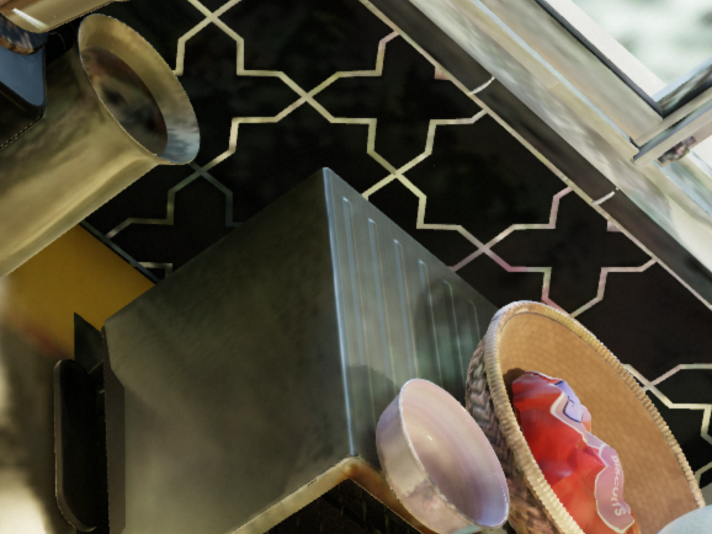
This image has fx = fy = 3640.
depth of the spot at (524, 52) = 2.85 m
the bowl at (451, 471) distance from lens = 2.51 m
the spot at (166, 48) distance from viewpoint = 2.75 m
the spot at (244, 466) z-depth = 2.51 m
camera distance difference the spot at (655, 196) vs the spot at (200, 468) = 0.39 m
